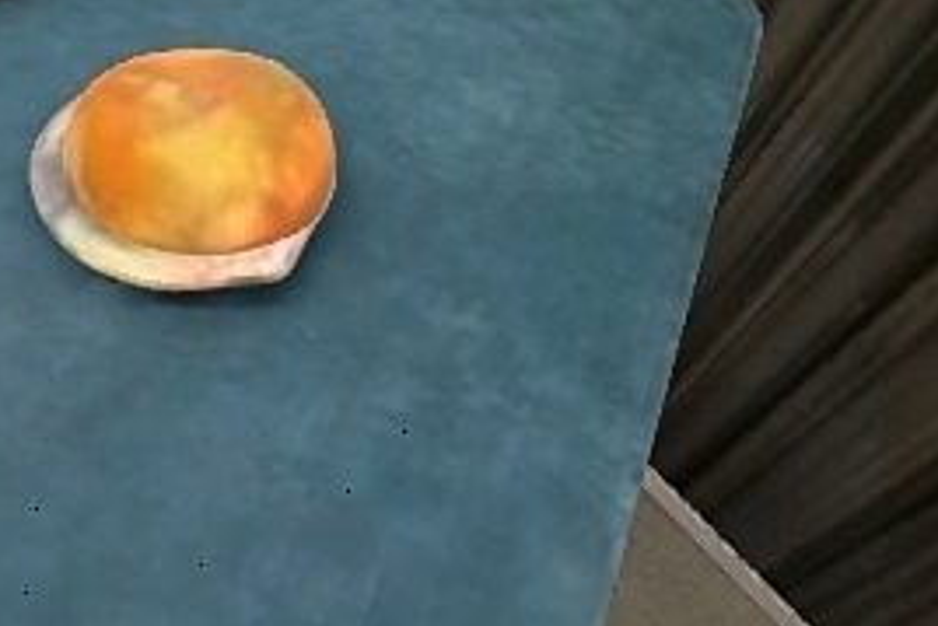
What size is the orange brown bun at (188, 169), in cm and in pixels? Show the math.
Physical size ~ 9.2 cm
Endpoints: (32, 169), (335, 169)
Size in pixels = 335 - 32 = 303 px
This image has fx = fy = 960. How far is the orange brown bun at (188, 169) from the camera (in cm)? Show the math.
Depth = focal length * physical size / size in pixels = 960 * 9.2 / 303 = 29.1 cm
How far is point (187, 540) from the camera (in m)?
0.258
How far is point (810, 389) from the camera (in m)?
0.885
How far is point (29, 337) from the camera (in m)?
0.279
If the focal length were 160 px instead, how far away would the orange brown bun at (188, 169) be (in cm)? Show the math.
Depth = focal length * physical size / size in pixels = 160 * 9.2 / 303 = 4.9 cm
